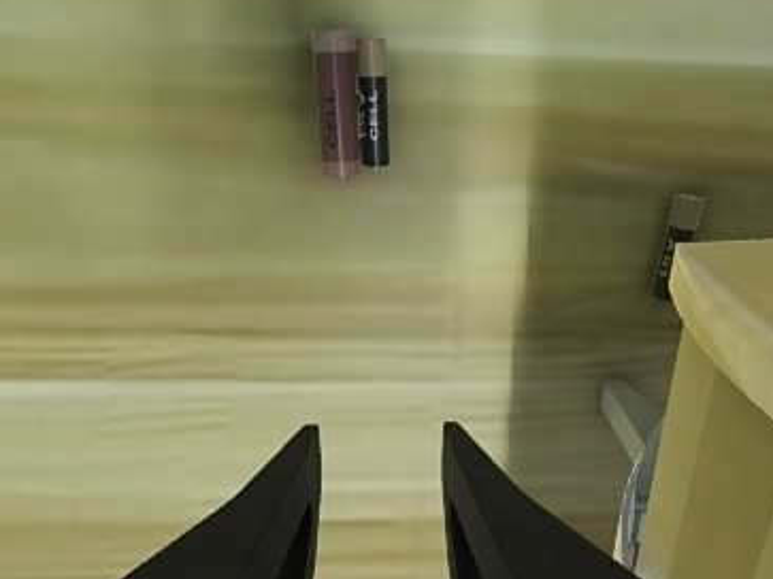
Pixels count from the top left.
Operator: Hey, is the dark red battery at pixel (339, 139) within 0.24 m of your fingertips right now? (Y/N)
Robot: Y
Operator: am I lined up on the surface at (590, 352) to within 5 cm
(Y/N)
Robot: N
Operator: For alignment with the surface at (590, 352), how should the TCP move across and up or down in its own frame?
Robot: It's 93 mm right and 55 mm down in the gripper's frame.
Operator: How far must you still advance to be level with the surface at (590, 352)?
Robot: 121 mm along the approach axis.
